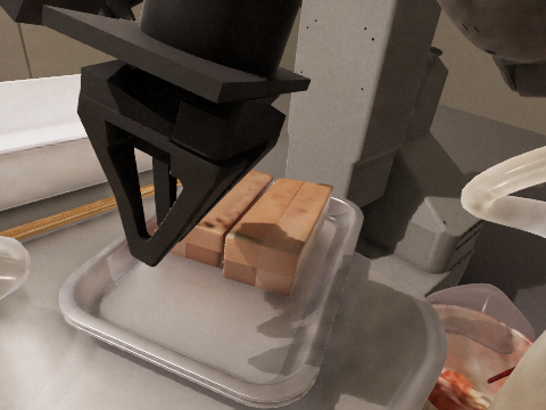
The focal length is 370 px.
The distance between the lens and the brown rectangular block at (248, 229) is 28.8 cm.
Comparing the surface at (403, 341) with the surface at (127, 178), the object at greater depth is the surface at (403, 341).
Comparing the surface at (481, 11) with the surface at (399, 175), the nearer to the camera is the surface at (481, 11).
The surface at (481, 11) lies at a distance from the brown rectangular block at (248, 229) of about 21.3 cm.
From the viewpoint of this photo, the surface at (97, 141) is 14.6 cm away.
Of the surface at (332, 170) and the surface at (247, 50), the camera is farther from the surface at (332, 170).
